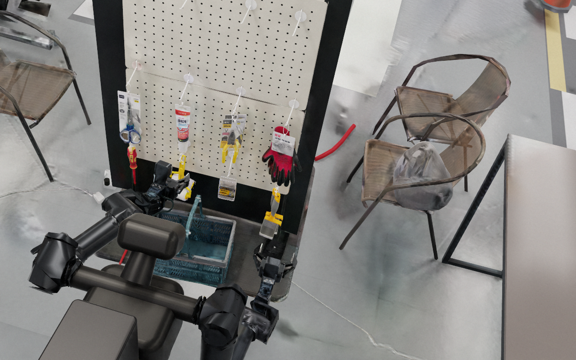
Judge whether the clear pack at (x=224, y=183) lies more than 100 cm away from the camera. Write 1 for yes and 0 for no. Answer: 1
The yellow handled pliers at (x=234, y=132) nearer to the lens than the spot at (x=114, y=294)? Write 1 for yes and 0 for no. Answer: 0
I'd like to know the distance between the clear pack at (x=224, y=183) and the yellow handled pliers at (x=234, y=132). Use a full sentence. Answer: The vector from the clear pack at (x=224, y=183) to the yellow handled pliers at (x=234, y=132) has a length of 26 cm.
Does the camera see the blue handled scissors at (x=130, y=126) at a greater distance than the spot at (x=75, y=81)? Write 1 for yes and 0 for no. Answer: 0
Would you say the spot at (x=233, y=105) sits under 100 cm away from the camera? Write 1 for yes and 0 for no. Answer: 0
